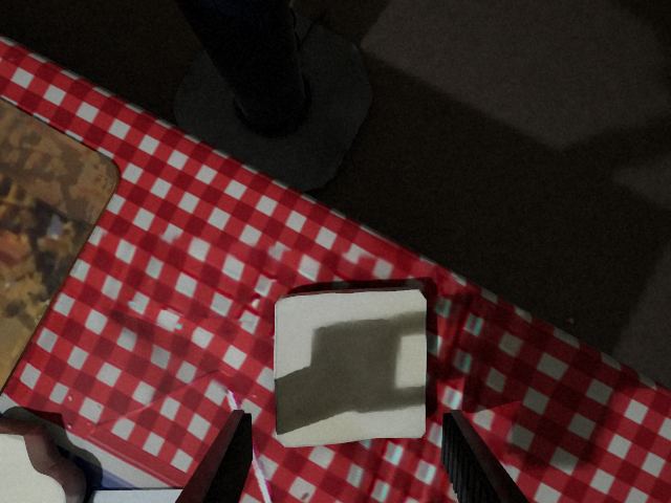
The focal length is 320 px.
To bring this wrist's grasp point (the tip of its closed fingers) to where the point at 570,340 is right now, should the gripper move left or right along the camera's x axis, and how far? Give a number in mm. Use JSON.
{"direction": "right", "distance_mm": 108}

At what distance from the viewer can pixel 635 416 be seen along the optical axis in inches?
5.89

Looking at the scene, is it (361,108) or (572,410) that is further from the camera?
(361,108)

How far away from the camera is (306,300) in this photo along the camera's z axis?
13.9 centimetres

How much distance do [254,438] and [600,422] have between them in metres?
0.162

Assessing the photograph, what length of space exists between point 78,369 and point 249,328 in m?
0.081

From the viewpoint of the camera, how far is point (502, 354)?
15.1 centimetres

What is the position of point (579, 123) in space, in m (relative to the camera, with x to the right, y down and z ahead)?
(0.700, -0.369, 0.918)

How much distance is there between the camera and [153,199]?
0.502 feet

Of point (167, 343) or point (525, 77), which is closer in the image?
point (167, 343)

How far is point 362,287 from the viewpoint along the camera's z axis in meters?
0.151

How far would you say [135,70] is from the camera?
0.922m

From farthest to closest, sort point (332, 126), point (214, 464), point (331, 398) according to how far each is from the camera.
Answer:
point (332, 126), point (331, 398), point (214, 464)

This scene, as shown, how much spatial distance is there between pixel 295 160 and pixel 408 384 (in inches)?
31.85

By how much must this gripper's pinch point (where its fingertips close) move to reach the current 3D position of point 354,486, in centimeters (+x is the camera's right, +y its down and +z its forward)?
(0.4, 3.8, 1.0)

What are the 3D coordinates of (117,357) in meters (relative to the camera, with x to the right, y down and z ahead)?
(-0.102, 0.050, 0.149)

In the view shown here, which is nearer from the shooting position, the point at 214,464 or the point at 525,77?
the point at 214,464

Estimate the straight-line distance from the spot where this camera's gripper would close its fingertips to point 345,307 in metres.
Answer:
0.047

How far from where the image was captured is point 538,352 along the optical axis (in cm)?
15.1

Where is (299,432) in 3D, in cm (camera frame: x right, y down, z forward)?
(-1.5, 7.7, 13.7)

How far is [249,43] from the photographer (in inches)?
20.91

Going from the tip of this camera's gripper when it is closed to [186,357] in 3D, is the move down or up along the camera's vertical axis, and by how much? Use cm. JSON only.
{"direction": "up", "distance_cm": 2.1}

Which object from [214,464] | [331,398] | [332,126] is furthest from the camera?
[332,126]

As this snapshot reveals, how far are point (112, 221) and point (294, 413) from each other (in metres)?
0.123

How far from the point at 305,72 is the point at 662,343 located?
1248 millimetres

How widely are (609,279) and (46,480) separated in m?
1.178

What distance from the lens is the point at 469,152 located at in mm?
914
